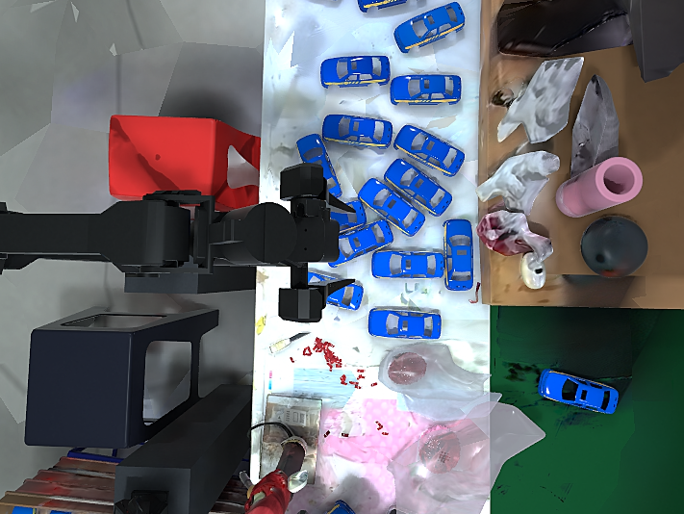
Along the camera's viewing axis, point (681, 98) is 33.8 inches out.
In this image, the depth of point (58, 372) is roughly 46.8 inches.
Comparing how far the dark irregular sheet at (587, 12) and point (284, 495) are from the camera, the nearer is point (284, 495).
The distance between the camera and the crumpled whitish scrap at (536, 114) comes out to 32.9 inches.
Measured in 3D, the distance from point (681, 98) to the dark irregular sheet at (587, 12) is 8.8 inches.
In camera coordinates, point (94, 407) has a depth of 46.6 inches.
Of point (116, 432) and point (286, 169), the more remote from the camera is point (116, 432).
